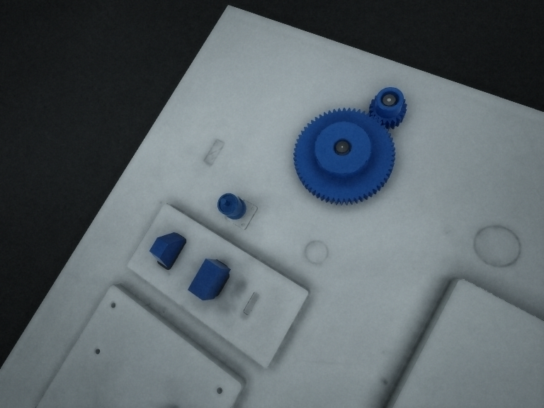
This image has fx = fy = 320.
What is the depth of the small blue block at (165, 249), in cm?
19.8
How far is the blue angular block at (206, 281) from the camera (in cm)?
18.3
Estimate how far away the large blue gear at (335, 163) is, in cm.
19.7
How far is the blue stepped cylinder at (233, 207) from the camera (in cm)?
19.6
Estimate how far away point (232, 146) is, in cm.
23.2
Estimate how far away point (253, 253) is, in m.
0.212
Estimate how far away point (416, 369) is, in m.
0.165
